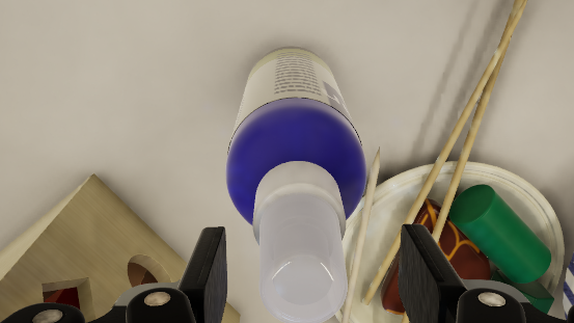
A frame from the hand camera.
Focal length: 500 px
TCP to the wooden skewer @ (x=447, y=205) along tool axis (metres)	0.135
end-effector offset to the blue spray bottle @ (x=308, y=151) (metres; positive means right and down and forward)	-0.001, -0.027, 0.013
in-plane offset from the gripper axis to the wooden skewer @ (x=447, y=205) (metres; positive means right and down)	0.083, 0.035
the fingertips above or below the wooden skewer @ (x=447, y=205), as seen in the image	below
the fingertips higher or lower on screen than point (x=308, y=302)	higher
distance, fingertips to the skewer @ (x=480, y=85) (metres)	0.158
